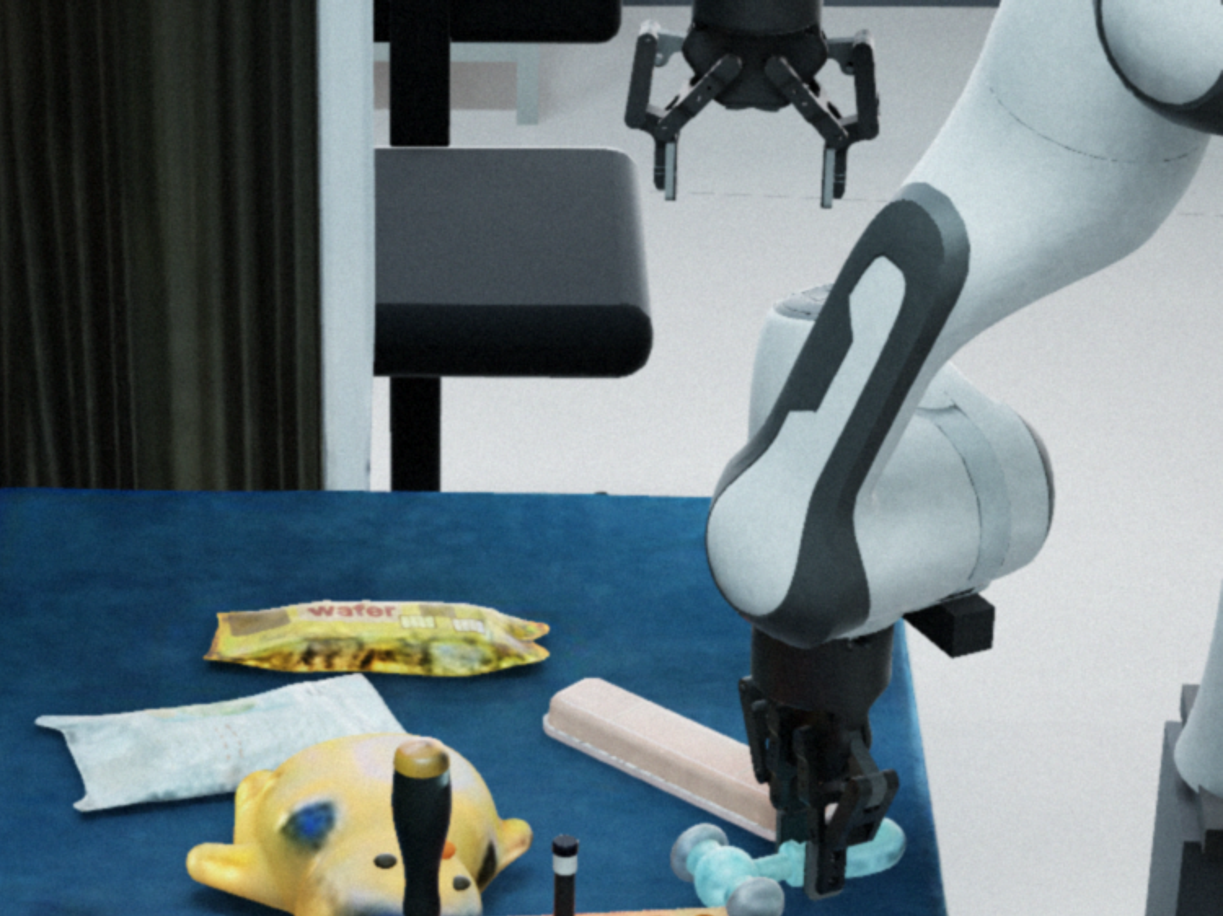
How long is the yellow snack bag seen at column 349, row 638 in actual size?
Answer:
0.7 ft
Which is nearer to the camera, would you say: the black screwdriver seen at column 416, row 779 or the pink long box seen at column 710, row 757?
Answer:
the black screwdriver
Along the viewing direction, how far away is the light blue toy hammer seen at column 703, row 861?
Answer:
6.9 ft
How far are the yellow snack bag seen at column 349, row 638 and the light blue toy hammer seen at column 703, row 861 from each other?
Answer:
1.2 ft
